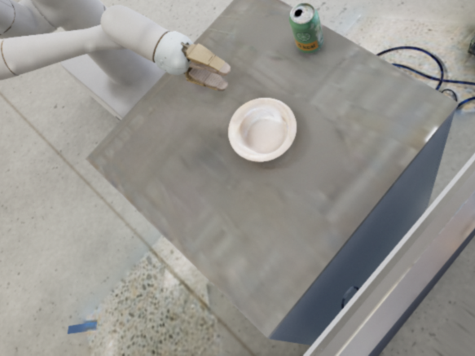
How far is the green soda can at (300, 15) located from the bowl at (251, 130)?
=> 277 millimetres
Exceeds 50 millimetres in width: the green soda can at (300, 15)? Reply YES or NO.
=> YES
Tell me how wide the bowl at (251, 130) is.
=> 152 millimetres
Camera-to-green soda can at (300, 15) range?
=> 1101 millimetres
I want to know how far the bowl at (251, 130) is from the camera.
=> 1146 millimetres
